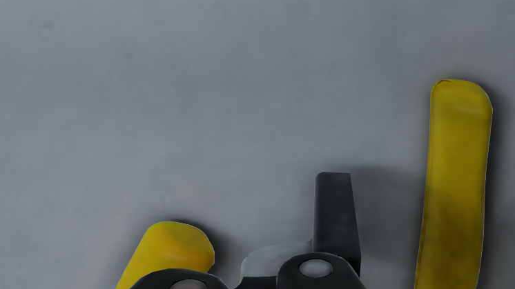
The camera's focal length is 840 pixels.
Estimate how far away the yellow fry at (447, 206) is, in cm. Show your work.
True span ≈ 1.3 cm
Edge pixels: (424, 205), (484, 210)
Span in pixels = √((484 - 424)² + (210 - 205)²) = 60 px
Depth = focal length × true span / span in pixels = 840 × 1.3 / 60 = 18.2 cm
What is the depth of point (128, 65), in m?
0.167
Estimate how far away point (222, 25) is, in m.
0.165
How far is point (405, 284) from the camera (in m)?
0.185
